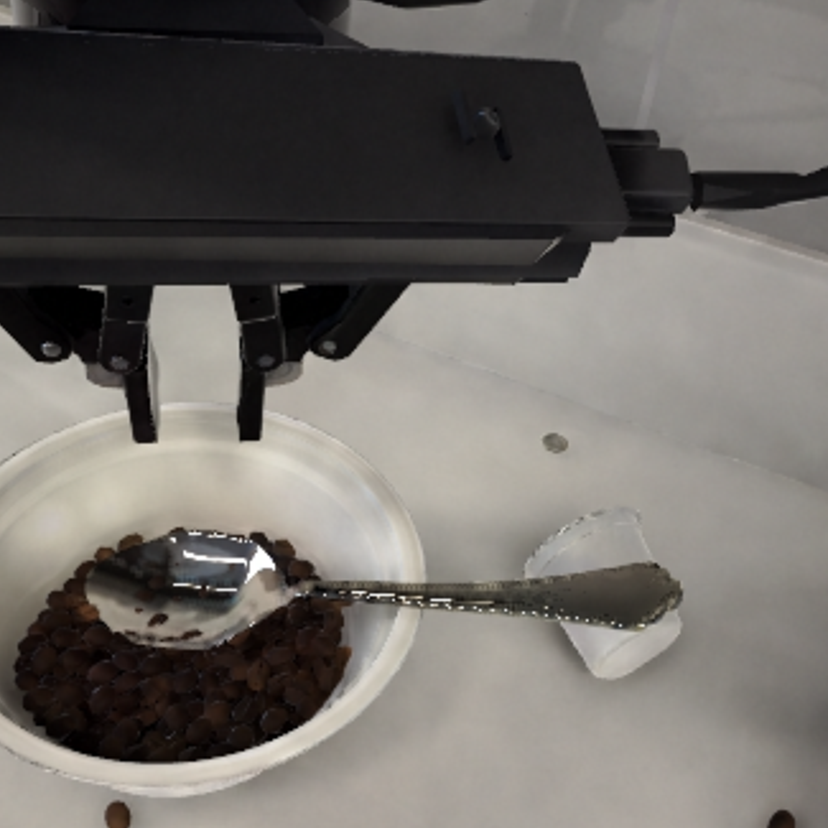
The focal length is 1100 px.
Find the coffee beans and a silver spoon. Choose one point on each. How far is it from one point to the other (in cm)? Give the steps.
Coffee beans: pixel (113, 699), depth: about 34.5 cm
Silver spoon: pixel (210, 559), depth: about 39.7 cm
Gap in the image plane: about 4.1 cm
Depth gap = 39.7 - 34.5 = 5.2 cm
Straight-line distance = sqrt(gap in the image plane^2 + depth gap^2) = sqrt(4.1^2 + 5.2^2) = 6.6 cm
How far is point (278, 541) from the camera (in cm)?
41.1
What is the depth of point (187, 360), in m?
0.520
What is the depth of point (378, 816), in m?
0.354
